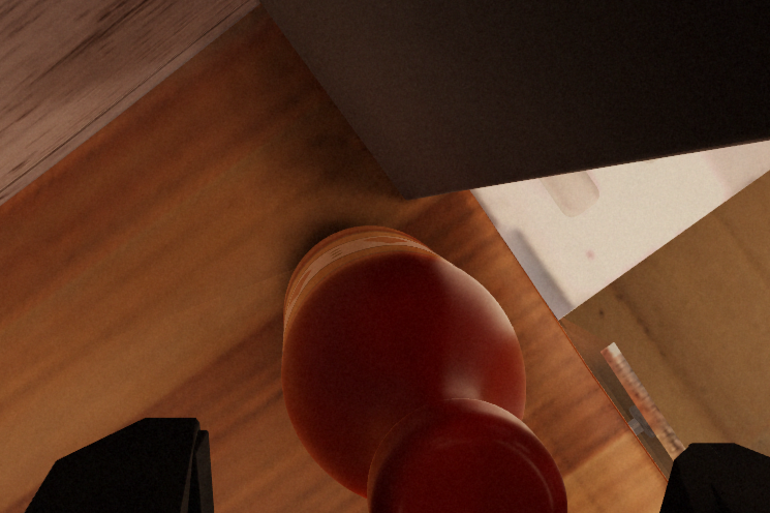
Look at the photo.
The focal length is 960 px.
<question>In image terms, is point (x=544, y=397) left of the end effector? Return a boolean.</question>
<answer>False</answer>
<question>What's the depth of the red sauce bottle in this frame? Tell me briefly.</question>
<answer>I'd say 4.1in.</answer>
<question>lateral/vertical alignment correction for point (x=468, y=334)
Tell me briefly.</question>
<answer>You'd go 0.3in to the right and 0.1in up.</answer>
